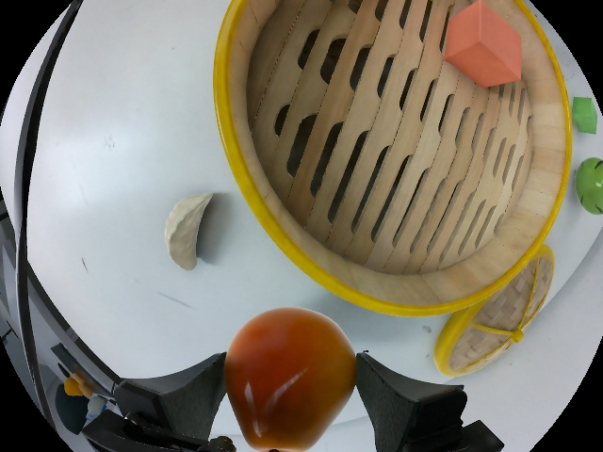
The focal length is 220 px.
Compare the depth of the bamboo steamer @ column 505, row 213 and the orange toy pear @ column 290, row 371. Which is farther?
bamboo steamer
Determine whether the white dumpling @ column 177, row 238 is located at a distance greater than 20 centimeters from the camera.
no
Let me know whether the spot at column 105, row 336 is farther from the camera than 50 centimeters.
no
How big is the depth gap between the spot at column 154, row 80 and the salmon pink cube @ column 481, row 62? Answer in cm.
4.5
